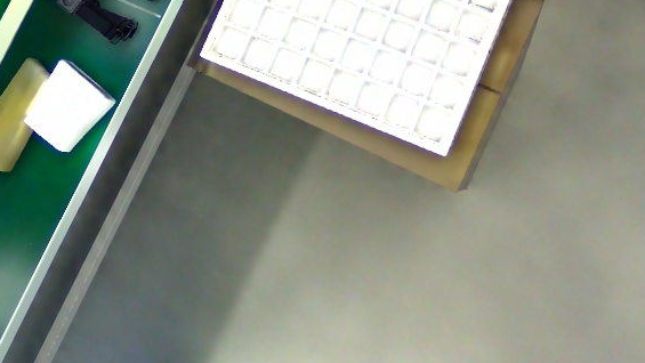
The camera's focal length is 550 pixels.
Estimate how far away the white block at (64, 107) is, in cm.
90.2
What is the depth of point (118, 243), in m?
1.708
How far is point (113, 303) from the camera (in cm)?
168.5
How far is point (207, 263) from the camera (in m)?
1.652
